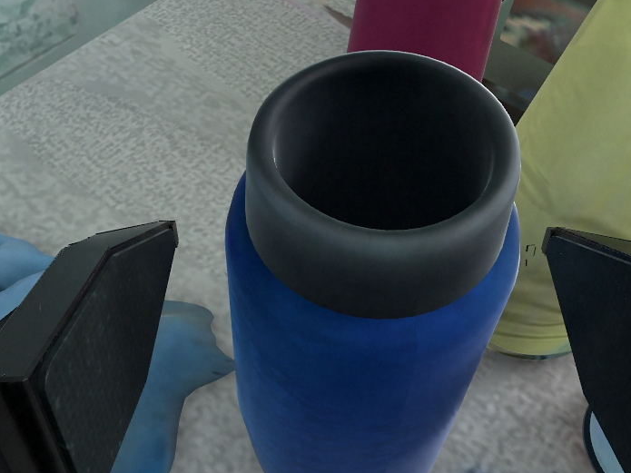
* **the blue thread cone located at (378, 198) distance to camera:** 0.10 m
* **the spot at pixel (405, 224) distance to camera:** 0.11 m
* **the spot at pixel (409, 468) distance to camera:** 0.12 m
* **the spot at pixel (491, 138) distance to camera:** 0.07 m
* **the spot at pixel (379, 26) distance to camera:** 0.22 m
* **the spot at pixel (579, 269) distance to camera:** 0.09 m
